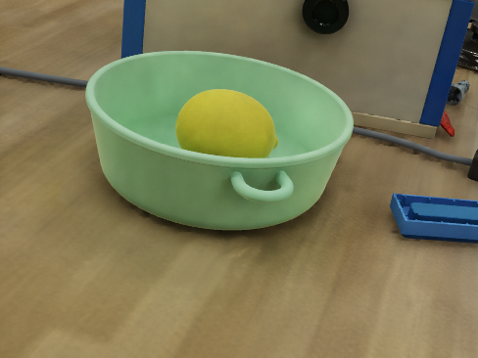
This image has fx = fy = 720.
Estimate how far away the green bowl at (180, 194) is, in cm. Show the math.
Physical span ≈ 13.4 cm
Edge pixels: (93, 125), (338, 156)
Span in the image = √((338 − 93)² + (156 − 125)²) = 247 px
Depth = focal length × physical span ÷ span in the image = 720 × 13.4 ÷ 247 = 39.1 cm
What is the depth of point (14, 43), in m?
0.59
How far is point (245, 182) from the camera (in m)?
0.38
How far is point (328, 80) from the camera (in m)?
0.55
